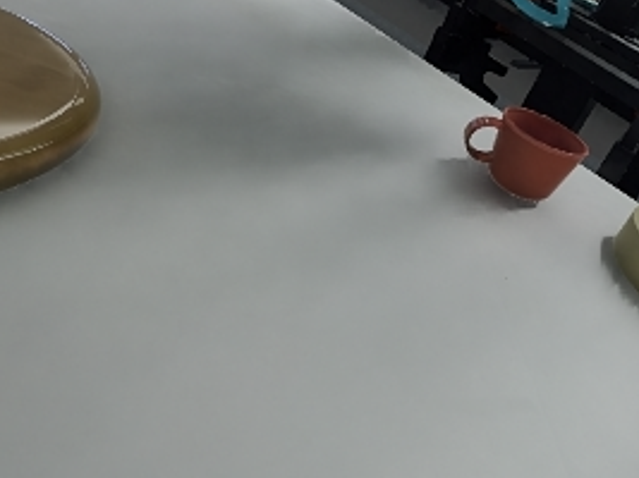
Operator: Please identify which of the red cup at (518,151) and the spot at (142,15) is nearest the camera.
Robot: the red cup at (518,151)
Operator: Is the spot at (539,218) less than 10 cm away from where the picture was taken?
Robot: no
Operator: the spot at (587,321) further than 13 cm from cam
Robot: yes
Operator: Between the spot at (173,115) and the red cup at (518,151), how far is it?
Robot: 18.3 cm
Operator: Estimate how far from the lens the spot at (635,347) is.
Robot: 23.6 cm
